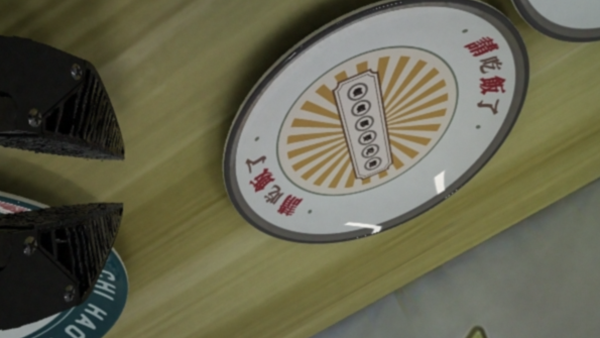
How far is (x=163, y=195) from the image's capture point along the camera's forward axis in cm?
28.0

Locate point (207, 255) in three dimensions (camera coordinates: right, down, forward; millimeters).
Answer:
(-62, 58, 335)

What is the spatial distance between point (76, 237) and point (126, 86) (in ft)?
0.31

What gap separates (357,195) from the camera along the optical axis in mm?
327

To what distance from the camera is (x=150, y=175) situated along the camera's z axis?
265 millimetres

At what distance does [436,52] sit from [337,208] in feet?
0.40

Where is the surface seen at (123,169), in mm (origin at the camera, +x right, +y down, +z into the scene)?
(-90, 0, 257)

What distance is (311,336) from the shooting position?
0.49 m

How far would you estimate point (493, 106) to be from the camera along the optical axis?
0.964 ft

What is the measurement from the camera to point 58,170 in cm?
24.4

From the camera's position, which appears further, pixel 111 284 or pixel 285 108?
pixel 111 284

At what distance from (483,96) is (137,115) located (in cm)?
19.3

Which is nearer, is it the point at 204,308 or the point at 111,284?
the point at 111,284

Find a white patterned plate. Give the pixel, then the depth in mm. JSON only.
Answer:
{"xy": [440, 74], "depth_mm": 271}

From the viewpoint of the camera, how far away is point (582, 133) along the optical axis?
370mm

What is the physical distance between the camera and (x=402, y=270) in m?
0.44

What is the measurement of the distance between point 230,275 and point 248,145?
0.462ft

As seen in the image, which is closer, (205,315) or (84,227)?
(84,227)
